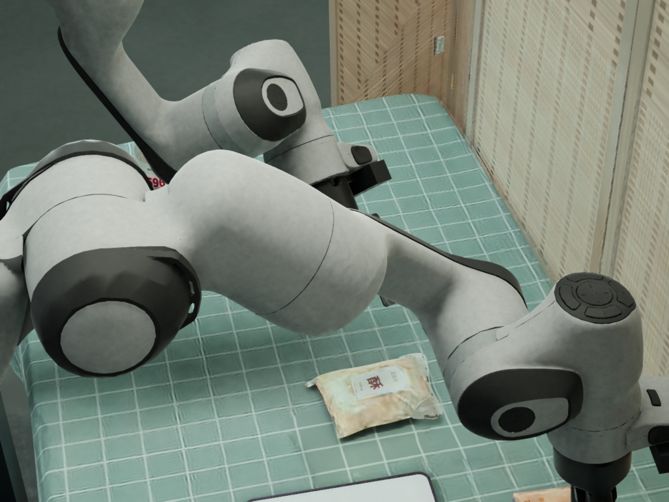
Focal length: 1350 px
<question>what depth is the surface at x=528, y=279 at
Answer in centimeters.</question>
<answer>187 centimeters</answer>
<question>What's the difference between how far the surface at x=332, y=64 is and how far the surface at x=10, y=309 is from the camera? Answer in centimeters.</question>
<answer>162 centimeters</answer>
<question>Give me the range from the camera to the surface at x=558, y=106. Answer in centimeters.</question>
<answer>176 centimeters</answer>
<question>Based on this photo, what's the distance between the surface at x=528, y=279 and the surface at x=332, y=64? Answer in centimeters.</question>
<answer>89 centimeters</answer>
